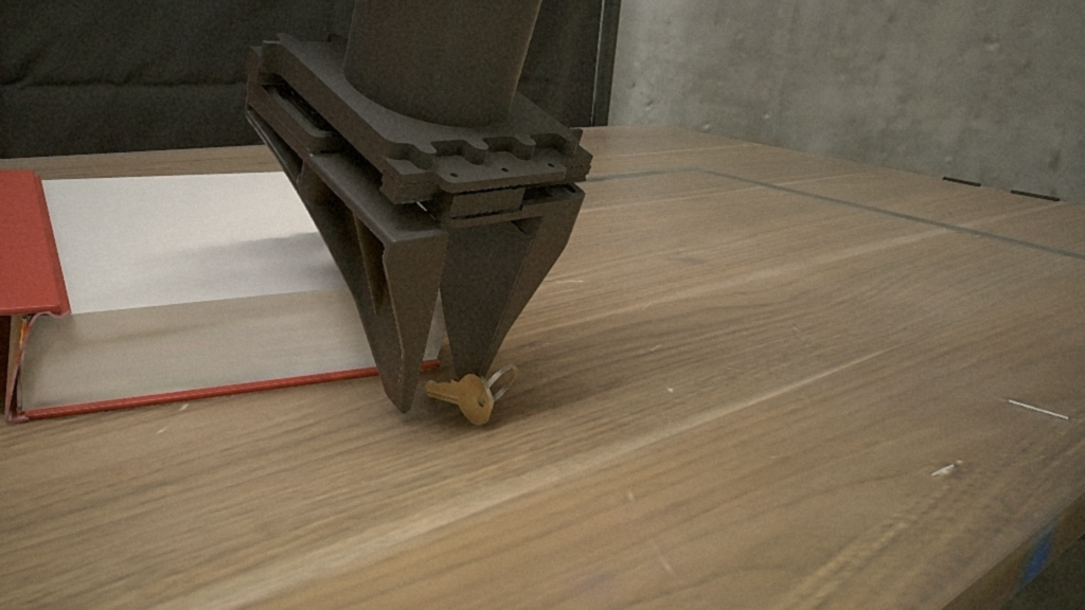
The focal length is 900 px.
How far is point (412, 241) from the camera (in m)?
0.267
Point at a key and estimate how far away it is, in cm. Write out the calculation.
Pixel: (473, 389)
Edge pixels: (469, 373), (479, 424)
Apparent size = √((479 - 469)² + (424 - 373)²) = 52 px
Actual size ≈ 1.9 cm
Distance = focal length · actual size / apparent size = 900 · 1.9 / 52 = 32.9 cm
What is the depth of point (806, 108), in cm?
104.3
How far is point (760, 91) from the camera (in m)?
1.087
